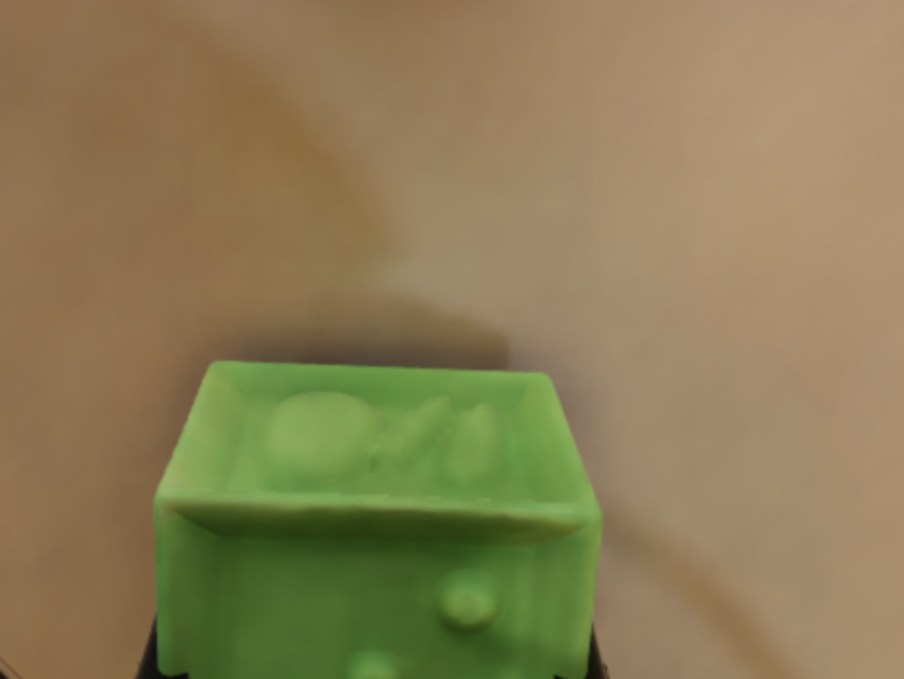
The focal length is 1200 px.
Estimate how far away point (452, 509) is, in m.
0.14
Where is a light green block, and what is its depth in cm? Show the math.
Position in the image: (359, 633)
Edges: (155, 587), (595, 587)
Span in pixels = 595 - 155 = 440 px
Physical span ≈ 5.3 cm
Distance from the camera = focal length * physical span / span in pixels = 1200 * 5.3 / 440 = 14.5 cm
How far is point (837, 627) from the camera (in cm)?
22.6
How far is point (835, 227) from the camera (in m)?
0.20
